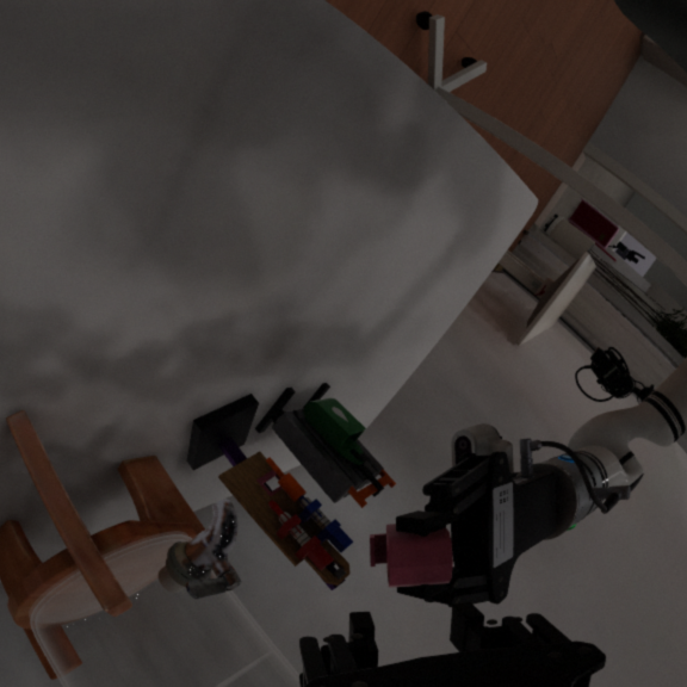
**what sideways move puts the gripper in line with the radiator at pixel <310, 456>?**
1.4 inches left

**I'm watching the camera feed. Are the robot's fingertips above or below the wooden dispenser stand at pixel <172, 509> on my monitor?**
Below

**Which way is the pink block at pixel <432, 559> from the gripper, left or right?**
Right

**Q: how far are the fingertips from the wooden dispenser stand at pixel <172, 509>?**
10.8 inches

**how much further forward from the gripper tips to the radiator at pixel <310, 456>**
13.0 inches

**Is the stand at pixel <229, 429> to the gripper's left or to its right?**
Left

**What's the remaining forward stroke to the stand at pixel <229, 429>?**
11.3 inches

